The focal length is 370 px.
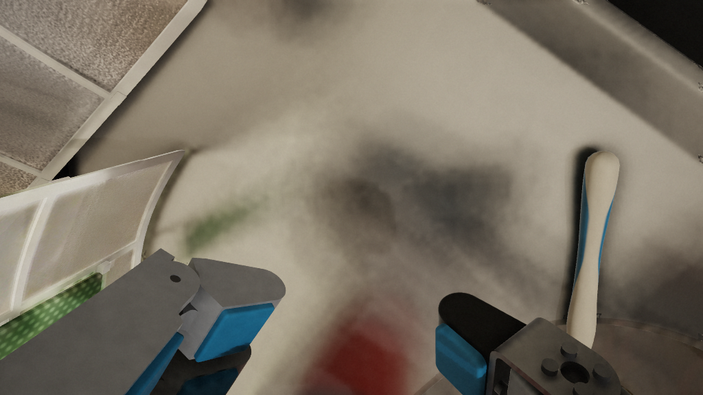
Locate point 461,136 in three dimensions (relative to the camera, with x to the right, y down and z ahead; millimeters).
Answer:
(66, -37, 225)

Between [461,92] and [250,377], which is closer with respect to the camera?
[461,92]

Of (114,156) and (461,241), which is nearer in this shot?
(461,241)

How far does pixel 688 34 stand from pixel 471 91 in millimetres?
686

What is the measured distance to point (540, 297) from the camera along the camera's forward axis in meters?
0.241

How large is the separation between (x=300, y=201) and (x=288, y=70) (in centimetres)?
8.8

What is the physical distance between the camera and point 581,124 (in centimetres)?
20.7

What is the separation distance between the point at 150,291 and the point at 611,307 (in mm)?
255

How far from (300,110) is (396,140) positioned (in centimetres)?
6.6

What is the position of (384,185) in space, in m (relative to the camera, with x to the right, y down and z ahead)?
(0.021, -0.008, 0.246)

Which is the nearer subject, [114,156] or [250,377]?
[114,156]

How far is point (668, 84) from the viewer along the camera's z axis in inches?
7.36

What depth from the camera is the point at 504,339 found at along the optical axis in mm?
109

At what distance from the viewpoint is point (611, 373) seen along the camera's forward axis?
89mm

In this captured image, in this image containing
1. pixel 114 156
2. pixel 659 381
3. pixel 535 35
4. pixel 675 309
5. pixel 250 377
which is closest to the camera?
pixel 535 35

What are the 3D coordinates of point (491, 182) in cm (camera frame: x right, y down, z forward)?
(8.5, -0.9, 22.8)

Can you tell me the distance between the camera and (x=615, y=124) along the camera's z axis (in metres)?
0.203

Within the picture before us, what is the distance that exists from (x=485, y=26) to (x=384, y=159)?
0.094m

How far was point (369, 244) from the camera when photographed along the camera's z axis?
0.857 ft

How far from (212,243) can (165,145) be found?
0.082 meters

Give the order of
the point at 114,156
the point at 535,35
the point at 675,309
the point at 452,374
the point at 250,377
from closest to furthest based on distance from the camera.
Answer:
the point at 452,374, the point at 535,35, the point at 675,309, the point at 114,156, the point at 250,377

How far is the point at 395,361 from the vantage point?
0.931ft

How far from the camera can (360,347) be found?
11.35 inches
